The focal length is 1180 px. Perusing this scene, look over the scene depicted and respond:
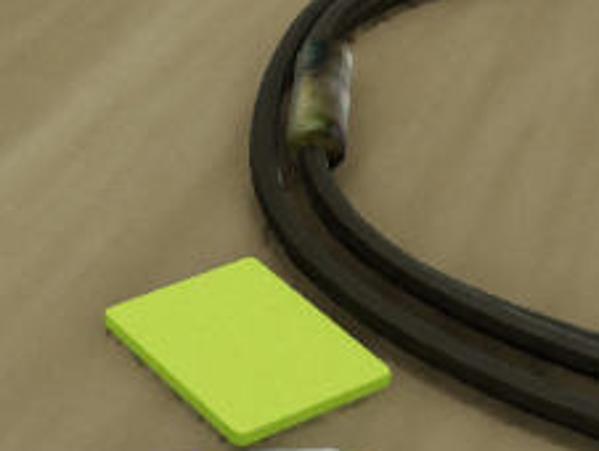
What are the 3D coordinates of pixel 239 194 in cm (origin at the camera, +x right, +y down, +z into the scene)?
(-1.2, -0.6, 24.3)

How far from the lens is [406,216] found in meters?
0.240

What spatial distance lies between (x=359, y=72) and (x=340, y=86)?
0.032 meters

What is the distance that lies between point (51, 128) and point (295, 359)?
0.305ft

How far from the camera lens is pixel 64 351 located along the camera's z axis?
0.202 meters

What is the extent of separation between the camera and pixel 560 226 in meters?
0.240

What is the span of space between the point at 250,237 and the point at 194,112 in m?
0.049

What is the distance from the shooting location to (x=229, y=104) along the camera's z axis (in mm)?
272

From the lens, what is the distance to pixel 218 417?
187 mm

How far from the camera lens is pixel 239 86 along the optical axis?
10.98 inches

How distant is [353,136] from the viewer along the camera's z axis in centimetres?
26.3

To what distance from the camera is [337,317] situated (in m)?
0.213

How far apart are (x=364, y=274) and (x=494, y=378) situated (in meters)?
0.038

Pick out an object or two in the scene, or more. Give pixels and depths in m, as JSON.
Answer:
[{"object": "lime-green square", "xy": [255, 370], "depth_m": 0.196}]

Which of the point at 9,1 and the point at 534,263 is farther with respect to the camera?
the point at 9,1

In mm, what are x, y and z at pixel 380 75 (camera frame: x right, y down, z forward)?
(19, -36, 286)
